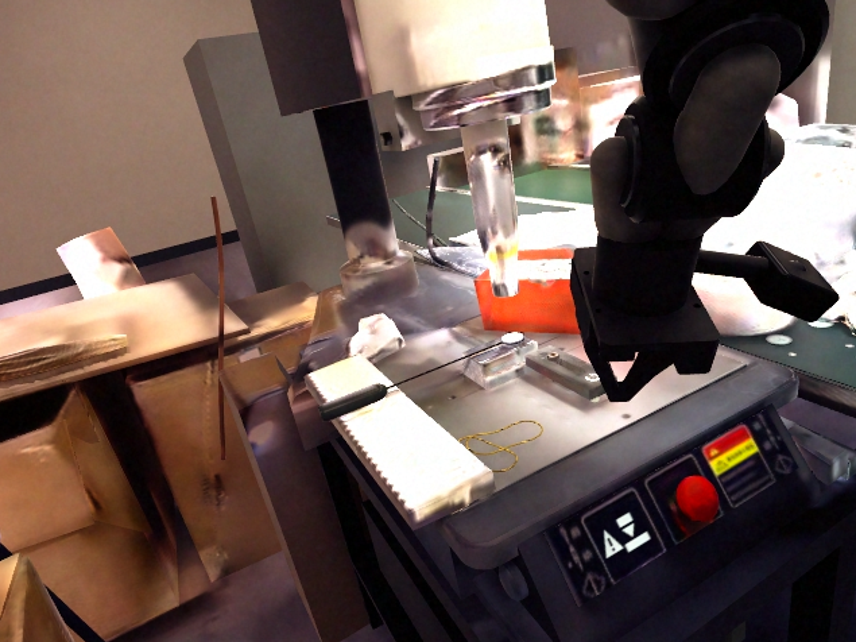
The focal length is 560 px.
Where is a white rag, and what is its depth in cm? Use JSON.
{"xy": [374, 337], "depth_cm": 69.7}
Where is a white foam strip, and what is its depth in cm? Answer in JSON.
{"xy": [423, 492], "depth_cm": 42.3}
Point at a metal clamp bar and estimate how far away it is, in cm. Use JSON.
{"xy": [585, 385], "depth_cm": 51.3}
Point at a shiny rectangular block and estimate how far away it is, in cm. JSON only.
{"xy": [484, 370], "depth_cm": 58.1}
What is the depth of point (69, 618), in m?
0.989
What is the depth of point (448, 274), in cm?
95.0
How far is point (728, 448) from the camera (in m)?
0.472
